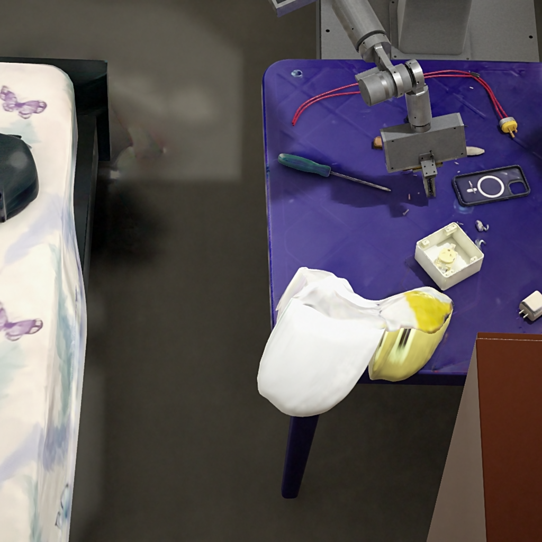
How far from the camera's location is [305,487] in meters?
4.306

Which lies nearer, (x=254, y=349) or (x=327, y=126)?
(x=327, y=126)

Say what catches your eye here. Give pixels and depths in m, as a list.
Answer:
- small white block (532, 304): 3.819 m
- white junction box (470, 258): 3.905 m
- clear phone case (491, 188): 4.007 m
- white plastic bag (317, 378): 3.616 m
- green handled screwdriver (301, 161): 3.997 m

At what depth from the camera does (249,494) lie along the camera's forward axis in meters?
4.290

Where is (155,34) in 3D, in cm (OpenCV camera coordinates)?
(-30.5, -62.3, 503.8)

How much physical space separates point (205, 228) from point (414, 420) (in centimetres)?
72.3

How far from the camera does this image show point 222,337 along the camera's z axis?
14.830ft

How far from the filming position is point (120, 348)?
4492 mm

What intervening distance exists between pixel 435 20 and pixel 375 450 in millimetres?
992

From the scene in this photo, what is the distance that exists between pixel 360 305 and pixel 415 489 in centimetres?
72.6

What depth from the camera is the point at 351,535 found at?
4.243 metres

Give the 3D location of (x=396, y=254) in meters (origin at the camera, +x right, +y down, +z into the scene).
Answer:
(0.256, -0.033, 3.906)

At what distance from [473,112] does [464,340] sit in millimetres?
584

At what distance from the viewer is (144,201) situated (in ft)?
15.529

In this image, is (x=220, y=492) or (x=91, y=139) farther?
(x=91, y=139)

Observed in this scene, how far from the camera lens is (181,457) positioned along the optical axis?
433.7 centimetres

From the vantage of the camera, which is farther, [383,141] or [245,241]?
[245,241]

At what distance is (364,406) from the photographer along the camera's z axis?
443.1 cm
